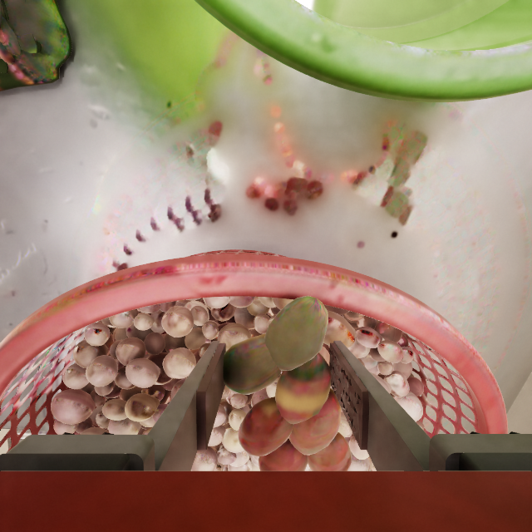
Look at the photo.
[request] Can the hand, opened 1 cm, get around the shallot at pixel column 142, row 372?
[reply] no
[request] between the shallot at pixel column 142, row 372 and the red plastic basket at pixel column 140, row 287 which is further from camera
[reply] shallot
